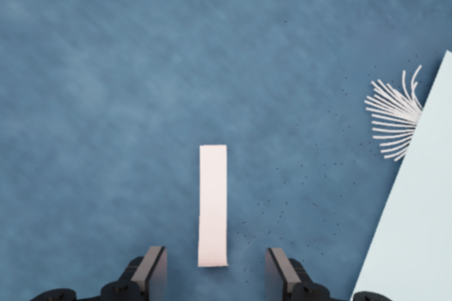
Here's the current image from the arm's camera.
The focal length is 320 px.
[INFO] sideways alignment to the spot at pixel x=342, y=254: Right: 0.072 metres.
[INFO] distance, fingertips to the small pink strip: 0.034 metres.
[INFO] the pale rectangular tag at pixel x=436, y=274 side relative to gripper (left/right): Right.
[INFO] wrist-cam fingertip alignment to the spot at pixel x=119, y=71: Left: 0.055 metres, up: 0.097 metres.
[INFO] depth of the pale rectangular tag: 0.184 metres.
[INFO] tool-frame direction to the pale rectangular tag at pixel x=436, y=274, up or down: Down.
